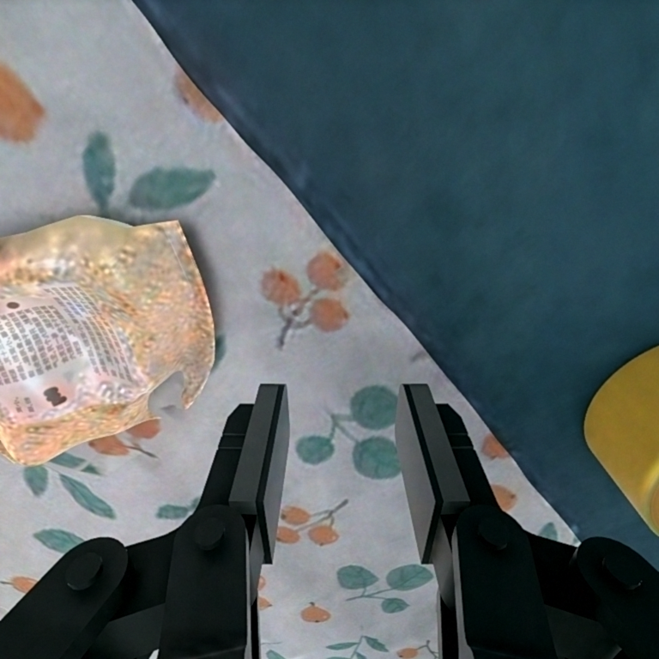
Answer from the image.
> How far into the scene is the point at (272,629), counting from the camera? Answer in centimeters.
roughly 33.3 cm
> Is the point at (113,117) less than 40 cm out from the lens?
yes
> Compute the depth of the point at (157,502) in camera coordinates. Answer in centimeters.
roughly 26.2 cm
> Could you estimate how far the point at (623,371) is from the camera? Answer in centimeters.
roughly 20.5 cm
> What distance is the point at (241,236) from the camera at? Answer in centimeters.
roughly 17.8 cm
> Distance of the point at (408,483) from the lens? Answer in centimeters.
roughly 9.8 cm
